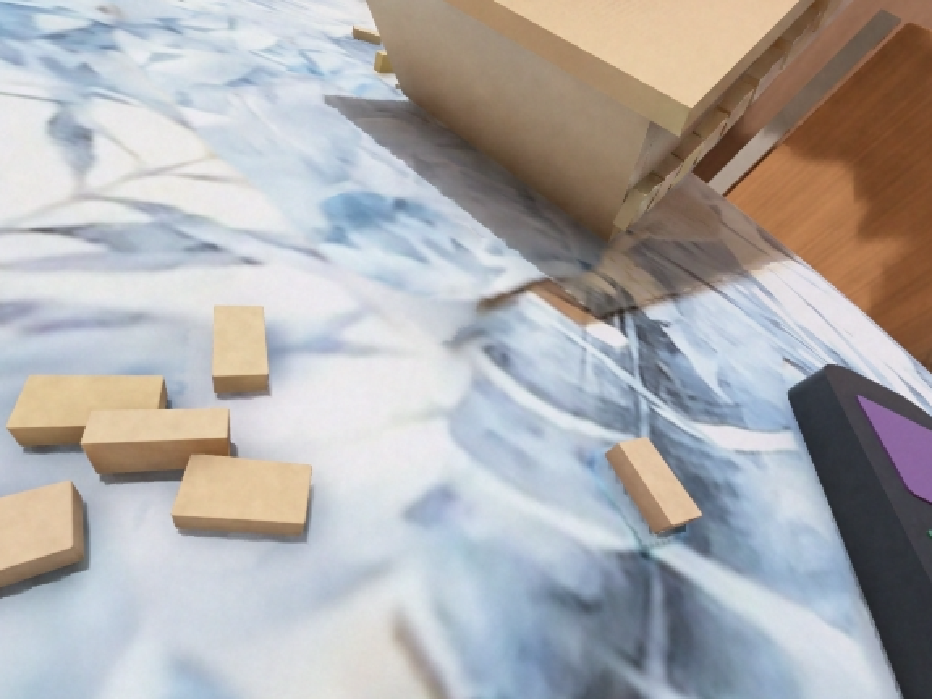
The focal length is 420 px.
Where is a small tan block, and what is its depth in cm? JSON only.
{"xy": [662, 510], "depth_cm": 9.0}
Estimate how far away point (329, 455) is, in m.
0.083
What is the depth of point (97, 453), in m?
0.064
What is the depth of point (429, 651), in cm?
6.6
